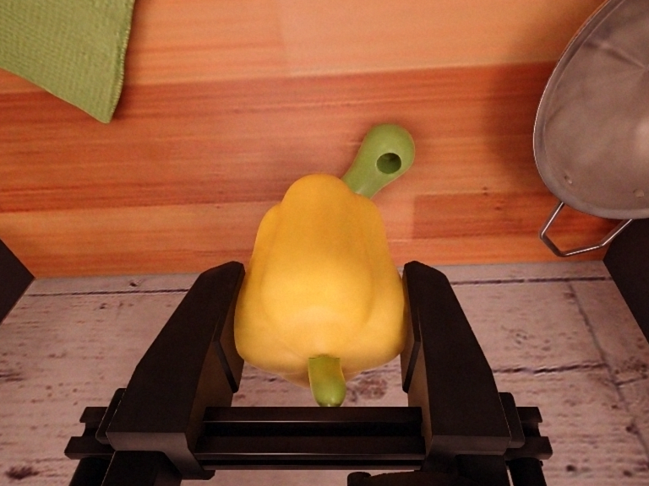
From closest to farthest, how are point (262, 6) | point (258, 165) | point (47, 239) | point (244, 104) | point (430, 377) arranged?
point (430, 377), point (262, 6), point (244, 104), point (258, 165), point (47, 239)

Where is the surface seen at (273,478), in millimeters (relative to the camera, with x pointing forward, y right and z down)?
(161, -19, 91)

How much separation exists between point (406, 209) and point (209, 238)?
0.350 ft

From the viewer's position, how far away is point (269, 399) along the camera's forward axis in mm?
185

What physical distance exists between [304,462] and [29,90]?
0.18 meters

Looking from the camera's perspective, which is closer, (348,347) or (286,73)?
(348,347)

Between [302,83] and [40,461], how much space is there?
187 millimetres

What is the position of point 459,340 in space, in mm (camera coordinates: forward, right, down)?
(92, 31, 22)

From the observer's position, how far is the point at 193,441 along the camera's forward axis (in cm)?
8.7

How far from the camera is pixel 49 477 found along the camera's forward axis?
17.3 centimetres

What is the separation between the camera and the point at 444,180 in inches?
7.52

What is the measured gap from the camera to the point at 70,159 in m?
0.20

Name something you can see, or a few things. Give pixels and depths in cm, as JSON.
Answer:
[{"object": "yellow pepper", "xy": [294, 279], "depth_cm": 9.8}]

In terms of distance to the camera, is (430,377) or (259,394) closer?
(430,377)

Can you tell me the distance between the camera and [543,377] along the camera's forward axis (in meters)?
0.18

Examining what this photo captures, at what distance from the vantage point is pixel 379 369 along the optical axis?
0.19 m

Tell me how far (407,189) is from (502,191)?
0.05 meters

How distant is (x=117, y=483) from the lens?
8.2cm
